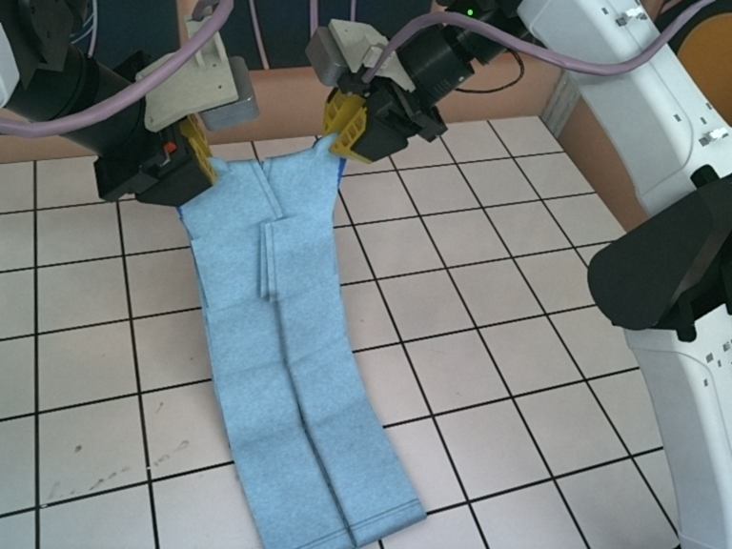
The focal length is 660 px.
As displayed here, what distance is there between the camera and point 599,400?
2.512 ft

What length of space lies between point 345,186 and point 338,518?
48.6 cm

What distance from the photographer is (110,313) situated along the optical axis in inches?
29.75

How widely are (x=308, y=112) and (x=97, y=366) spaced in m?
0.50

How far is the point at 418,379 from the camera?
752 mm

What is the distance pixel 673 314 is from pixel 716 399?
7.7cm

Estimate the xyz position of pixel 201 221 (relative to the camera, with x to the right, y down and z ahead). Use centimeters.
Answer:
(-14.8, -4.8, 59.0)

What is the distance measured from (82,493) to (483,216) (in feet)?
2.03

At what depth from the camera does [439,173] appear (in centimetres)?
99.8

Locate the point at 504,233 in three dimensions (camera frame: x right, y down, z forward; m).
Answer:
(0.197, -0.057, 0.930)

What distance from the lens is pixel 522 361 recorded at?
0.79 m

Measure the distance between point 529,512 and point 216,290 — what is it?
1.260 ft

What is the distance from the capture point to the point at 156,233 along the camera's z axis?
33.23 inches

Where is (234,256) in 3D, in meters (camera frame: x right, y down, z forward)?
(-0.123, -0.017, 0.615)

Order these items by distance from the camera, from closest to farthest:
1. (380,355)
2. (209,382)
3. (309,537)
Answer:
1. (309,537)
2. (209,382)
3. (380,355)

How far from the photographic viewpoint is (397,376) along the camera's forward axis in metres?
0.75

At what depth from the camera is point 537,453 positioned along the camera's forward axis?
0.71 m

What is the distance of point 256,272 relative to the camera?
2.071ft

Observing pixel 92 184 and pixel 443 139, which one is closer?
pixel 92 184

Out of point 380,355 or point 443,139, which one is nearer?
point 380,355

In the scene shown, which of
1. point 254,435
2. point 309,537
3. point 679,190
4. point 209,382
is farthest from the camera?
point 209,382

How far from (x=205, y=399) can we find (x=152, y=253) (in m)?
0.22
